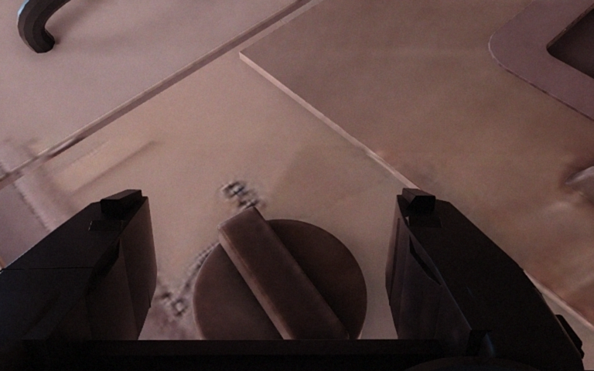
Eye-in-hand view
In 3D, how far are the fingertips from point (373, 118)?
The gap between the jaw tips and point (373, 118) is about 66 millimetres.

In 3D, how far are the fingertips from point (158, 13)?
The gap between the jaw tips and point (158, 13) is about 125 millimetres.

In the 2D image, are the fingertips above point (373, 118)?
No.

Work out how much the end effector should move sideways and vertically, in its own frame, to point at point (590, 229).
The sideways and vertical offset from the gripper's axis to point (590, 229) is 86 millimetres right and 12 millimetres down.

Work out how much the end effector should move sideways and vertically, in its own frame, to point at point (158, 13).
The sideways and vertical offset from the gripper's axis to point (158, 13) is 48 millimetres left and 34 millimetres up.

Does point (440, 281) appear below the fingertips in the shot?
Yes.

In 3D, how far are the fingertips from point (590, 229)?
The gap between the jaw tips and point (590, 229) is about 90 millimetres.

